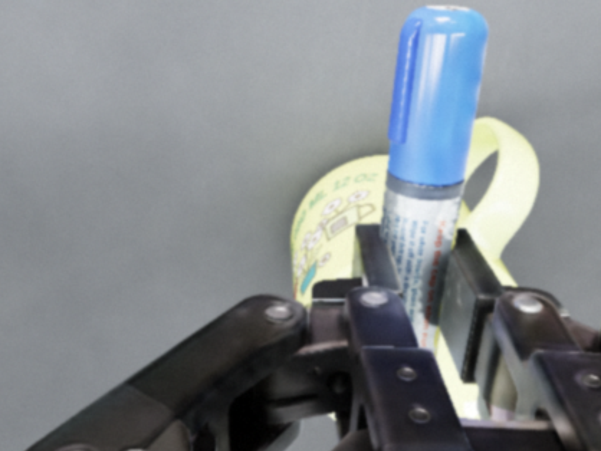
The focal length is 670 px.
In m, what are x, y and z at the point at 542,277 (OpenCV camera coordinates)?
(0.121, 0.026, 0.337)

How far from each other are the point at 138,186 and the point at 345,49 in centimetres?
11.4

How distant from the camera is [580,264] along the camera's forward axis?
0.335m

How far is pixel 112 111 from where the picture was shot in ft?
0.977

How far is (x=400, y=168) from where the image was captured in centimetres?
14.9

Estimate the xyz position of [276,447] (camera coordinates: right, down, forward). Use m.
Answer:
(-0.004, 0.041, 0.122)

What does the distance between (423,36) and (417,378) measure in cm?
7.2

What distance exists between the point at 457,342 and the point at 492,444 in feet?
0.175

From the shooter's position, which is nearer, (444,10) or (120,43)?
(444,10)

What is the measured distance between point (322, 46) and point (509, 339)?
0.198 m

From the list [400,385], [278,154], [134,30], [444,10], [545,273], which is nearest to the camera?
[400,385]

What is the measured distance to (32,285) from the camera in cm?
33.1

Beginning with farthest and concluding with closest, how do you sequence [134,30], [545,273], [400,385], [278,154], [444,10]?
[545,273], [278,154], [134,30], [444,10], [400,385]

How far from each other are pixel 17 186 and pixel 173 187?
0.073m

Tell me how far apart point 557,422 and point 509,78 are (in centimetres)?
22.9

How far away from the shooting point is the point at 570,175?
316 millimetres

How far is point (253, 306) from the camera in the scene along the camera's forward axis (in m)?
0.122

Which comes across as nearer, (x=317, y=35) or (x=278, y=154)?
(x=317, y=35)

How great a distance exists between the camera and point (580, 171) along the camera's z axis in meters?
0.316

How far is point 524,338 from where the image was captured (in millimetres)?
117

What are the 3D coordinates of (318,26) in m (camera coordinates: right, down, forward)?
(0.008, -0.085, 0.286)

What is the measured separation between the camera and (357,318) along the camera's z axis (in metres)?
0.121

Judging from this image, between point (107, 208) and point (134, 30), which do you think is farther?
point (107, 208)
